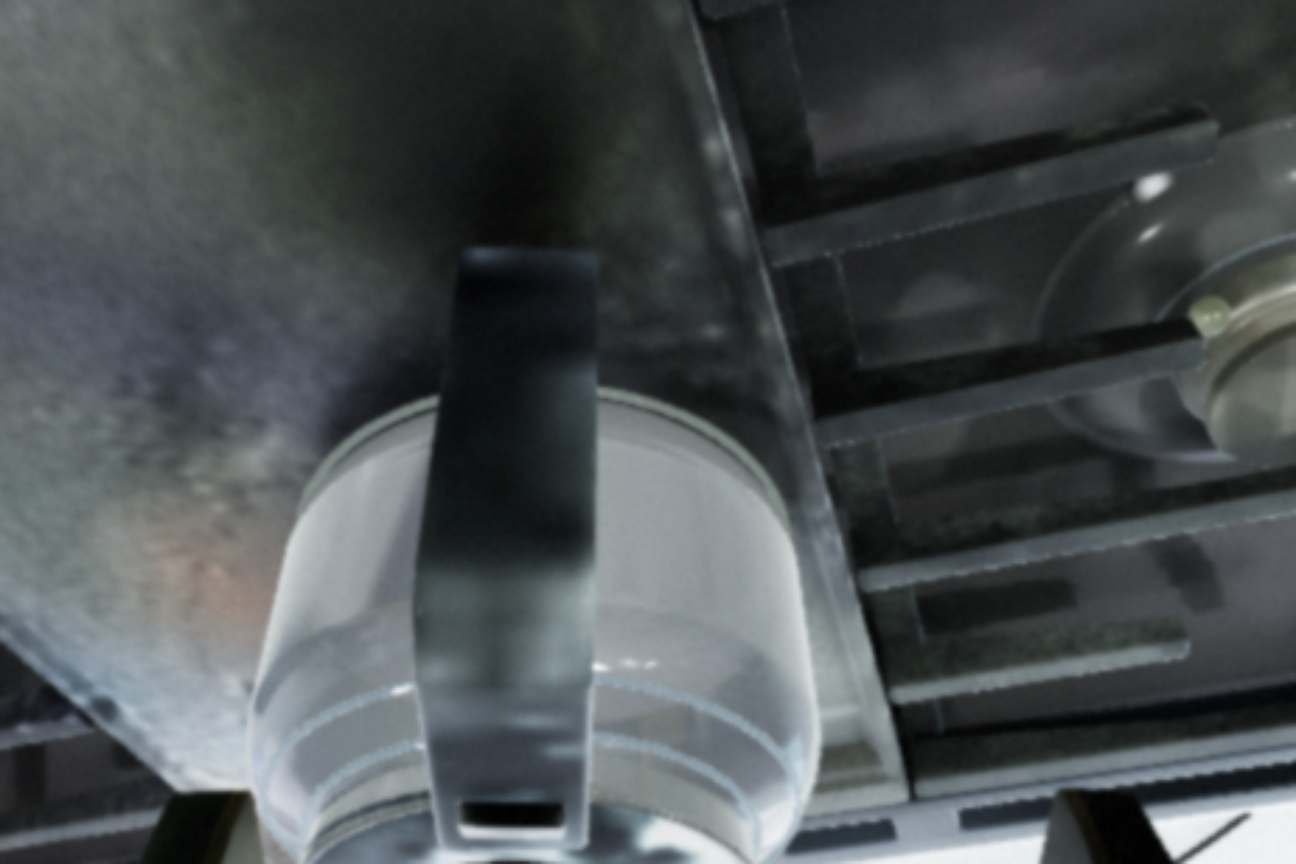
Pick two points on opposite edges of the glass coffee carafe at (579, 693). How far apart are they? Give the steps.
Physical span ≈ 12.9 cm
Edge pixels: (297, 508), (793, 834)
Apparent span = √((793 − 297)² + (834 − 508)²) = 594 px
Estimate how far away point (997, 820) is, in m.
0.425
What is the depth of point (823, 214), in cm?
23.8
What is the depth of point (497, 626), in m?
0.174
